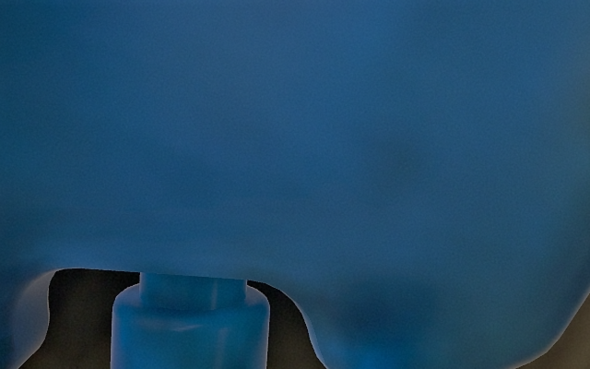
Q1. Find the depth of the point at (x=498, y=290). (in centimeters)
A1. From the look of it, the point at (x=498, y=290) is 6.3 cm from the camera.

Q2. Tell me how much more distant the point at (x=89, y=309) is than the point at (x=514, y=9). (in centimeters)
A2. The range offset of the point at (x=89, y=309) beyond the point at (x=514, y=9) is 2.3 cm.

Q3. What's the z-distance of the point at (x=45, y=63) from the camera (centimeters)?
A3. The point at (x=45, y=63) has a depth from the camera of 5.9 cm.

